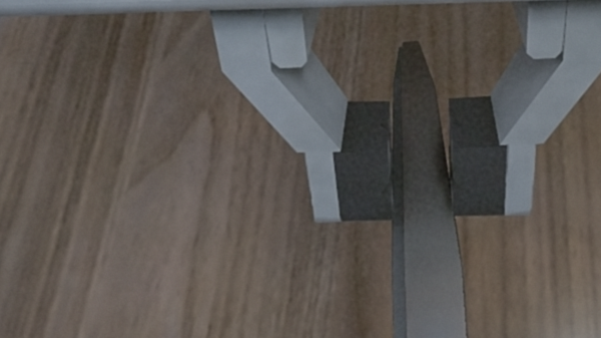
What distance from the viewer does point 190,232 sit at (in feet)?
0.91

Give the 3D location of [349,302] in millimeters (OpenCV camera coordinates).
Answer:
(17, 45, 256)

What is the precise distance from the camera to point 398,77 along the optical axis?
0.15 m

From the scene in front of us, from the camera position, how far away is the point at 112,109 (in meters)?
0.30

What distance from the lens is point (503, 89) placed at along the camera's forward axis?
133 mm

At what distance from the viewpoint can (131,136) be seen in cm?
29.7

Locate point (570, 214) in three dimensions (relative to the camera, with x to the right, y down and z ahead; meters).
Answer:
(0.096, 0.016, 0.255)

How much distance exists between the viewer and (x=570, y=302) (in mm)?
242

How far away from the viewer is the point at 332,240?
0.27 metres

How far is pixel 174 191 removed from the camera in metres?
0.28

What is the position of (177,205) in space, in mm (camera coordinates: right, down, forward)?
(-43, 13, 282)

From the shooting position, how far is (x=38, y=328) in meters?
0.27

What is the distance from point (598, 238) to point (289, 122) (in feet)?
0.54
